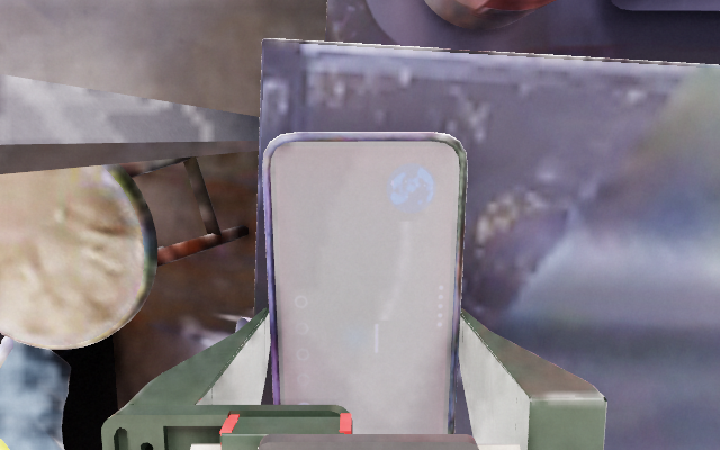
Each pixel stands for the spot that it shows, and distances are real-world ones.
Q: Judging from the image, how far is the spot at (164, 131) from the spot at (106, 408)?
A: Approx. 95.3 centimeters.
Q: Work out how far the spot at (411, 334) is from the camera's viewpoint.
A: Approx. 19.0 centimeters.
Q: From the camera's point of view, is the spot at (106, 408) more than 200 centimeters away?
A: No.
